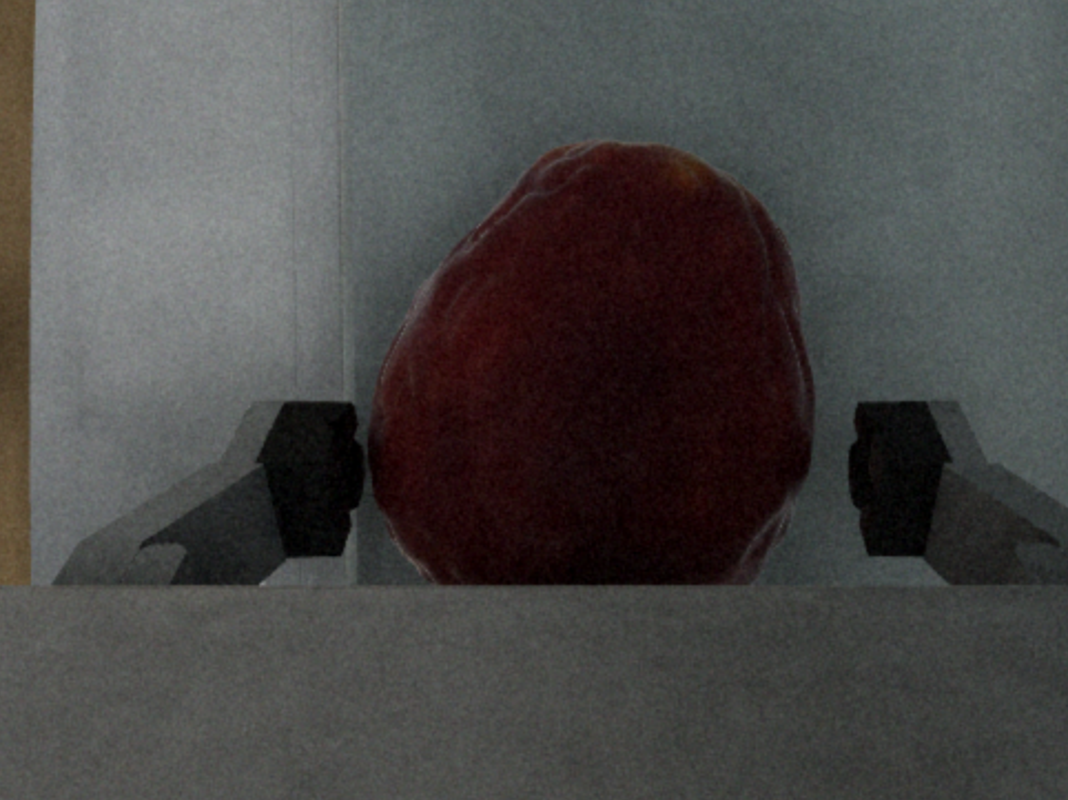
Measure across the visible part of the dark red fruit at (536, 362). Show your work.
Real size: about 6.4 cm
Opposite edges: (381, 362), (810, 362)
Size in pixels = 810 - 381 = 429 px
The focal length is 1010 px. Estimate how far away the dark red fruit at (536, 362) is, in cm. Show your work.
Depth = focal length * real size / size in pixels = 1010 * 6.4 / 429 = 15.1 cm
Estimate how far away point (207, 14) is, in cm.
22.5
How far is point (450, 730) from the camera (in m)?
0.09
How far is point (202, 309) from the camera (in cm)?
22.9
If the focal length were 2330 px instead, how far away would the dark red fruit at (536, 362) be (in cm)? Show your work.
Depth = focal length * real size / size in pixels = 2330 * 6.4 / 429 = 34.8 cm
